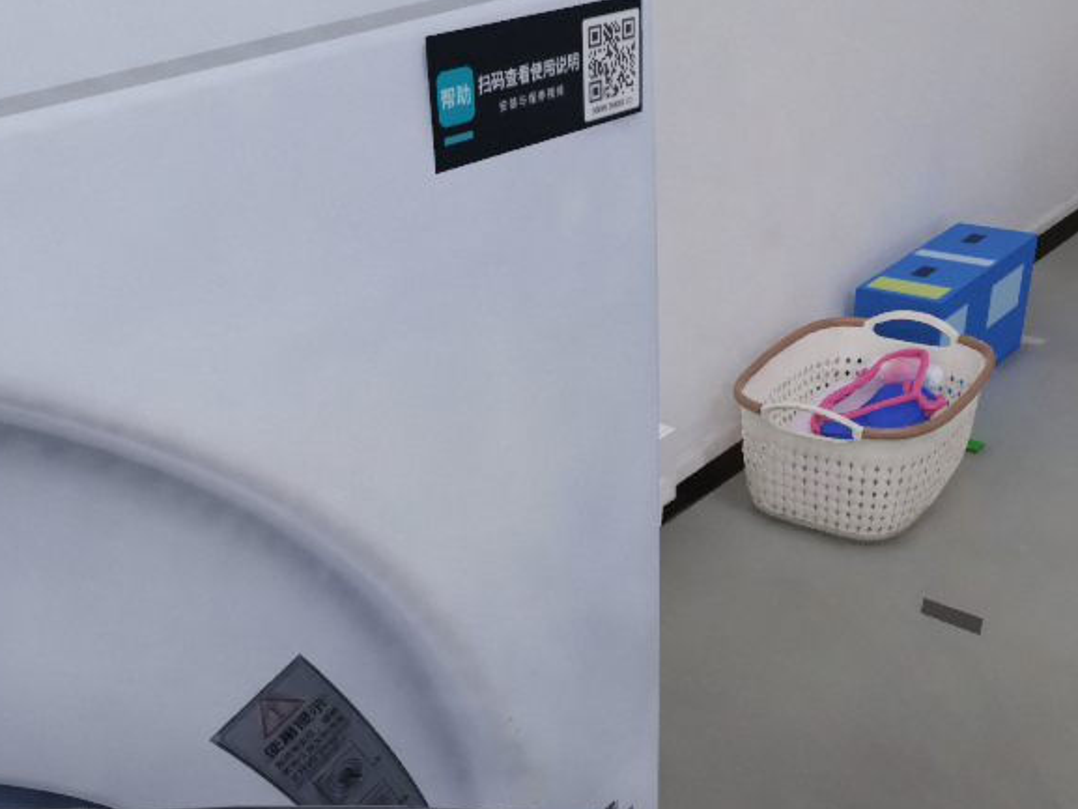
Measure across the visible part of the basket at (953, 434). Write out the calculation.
Actual span ≈ 26.7 cm
Edges: (738, 375), (963, 454)
Span in the image = √((963 − 738)² + (454 − 375)²) = 238 px
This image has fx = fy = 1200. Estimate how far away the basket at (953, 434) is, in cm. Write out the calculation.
Distance = focal length × actual span / span in the image = 1200 × 26.7 / 238 = 134.6 cm
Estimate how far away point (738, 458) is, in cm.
149.4
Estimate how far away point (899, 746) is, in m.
1.06
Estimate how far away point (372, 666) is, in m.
0.29
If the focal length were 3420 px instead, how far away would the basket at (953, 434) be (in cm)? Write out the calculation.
Distance = focal length × actual span / span in the image = 3420 × 26.7 / 238 = 383.7 cm
